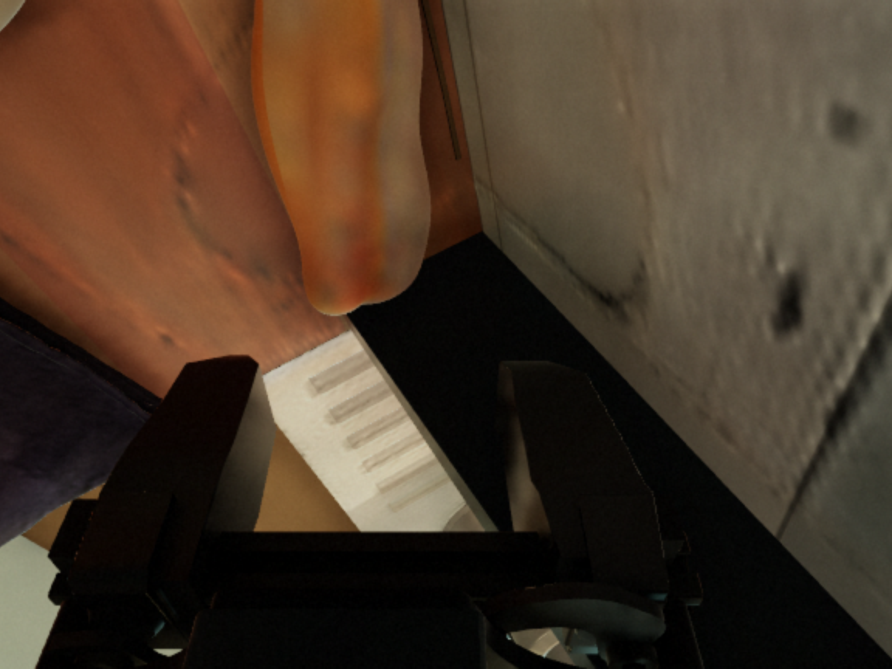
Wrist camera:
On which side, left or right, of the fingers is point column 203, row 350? left
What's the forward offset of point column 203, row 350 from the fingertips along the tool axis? 4.0 cm
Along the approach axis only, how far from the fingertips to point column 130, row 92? 4.2 cm
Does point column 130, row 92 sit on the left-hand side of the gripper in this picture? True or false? true
